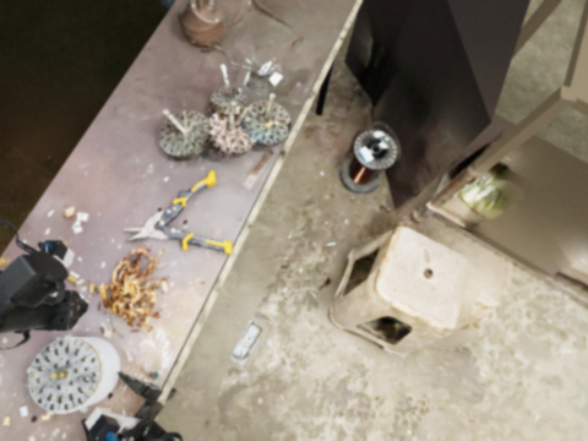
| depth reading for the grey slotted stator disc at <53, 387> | 68.7cm |
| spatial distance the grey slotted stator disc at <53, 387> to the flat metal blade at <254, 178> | 57.7cm |
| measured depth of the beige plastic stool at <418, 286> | 116.3cm |
